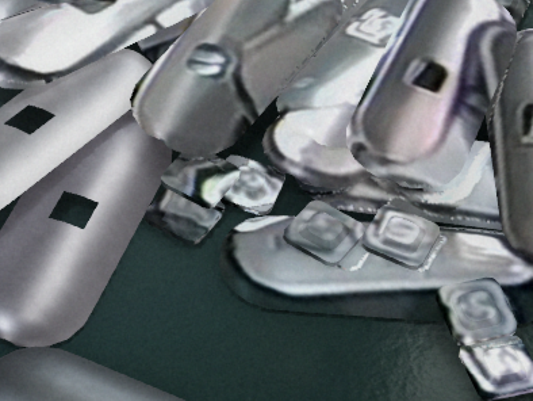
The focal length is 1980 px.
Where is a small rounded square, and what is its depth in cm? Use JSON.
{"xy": [311, 225], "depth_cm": 31.7}
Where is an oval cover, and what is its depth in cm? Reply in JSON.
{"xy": [287, 30], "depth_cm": 34.7}
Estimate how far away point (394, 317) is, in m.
0.311
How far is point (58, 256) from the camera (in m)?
0.313
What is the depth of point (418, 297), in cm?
31.2
